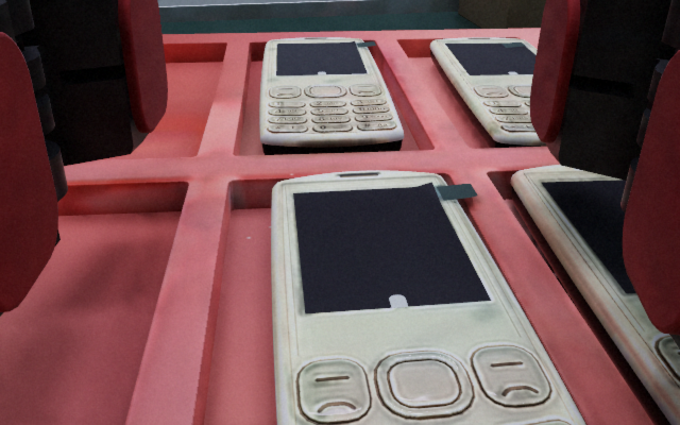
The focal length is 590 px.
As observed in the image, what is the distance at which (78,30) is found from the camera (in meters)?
0.121

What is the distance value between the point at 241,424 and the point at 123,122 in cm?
7.0

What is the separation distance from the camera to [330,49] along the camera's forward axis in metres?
0.302

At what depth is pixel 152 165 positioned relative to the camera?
0.636 feet

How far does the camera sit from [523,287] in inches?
5.50

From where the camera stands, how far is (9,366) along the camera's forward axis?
0.433ft

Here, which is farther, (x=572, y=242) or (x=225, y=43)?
(x=225, y=43)

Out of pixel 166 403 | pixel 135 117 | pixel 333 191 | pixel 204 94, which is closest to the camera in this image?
pixel 166 403

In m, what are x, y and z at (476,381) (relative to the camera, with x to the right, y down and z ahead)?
(0.025, 0.032, 0.111)

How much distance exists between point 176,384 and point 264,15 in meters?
0.400

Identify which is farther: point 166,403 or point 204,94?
point 204,94

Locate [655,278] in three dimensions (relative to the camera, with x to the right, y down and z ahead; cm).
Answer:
(4.2, 0.9, 7.9)

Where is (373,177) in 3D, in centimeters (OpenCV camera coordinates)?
(1.0, -1.1, 18.1)

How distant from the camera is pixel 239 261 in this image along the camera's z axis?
0.166 m

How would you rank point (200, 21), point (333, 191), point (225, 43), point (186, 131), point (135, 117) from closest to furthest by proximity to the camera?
point (135, 117), point (333, 191), point (186, 131), point (225, 43), point (200, 21)

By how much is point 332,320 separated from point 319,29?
35.2 centimetres

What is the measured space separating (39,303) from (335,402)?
88 mm

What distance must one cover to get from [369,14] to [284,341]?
0.408m

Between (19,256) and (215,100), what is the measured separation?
174 mm

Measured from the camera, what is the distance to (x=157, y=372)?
0.116 m

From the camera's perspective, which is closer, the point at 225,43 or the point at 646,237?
the point at 646,237

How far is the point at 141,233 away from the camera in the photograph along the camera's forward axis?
0.586ft

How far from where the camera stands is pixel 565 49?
126 millimetres
